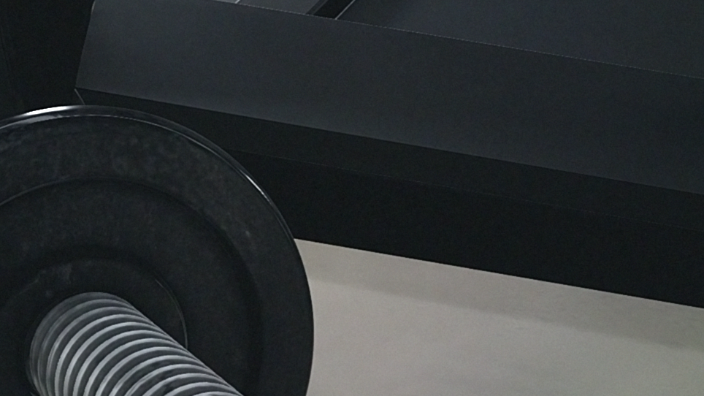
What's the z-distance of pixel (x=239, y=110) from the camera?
0.929 m
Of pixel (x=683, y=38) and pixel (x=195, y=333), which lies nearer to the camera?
pixel (x=195, y=333)
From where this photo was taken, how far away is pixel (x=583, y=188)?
0.897 m
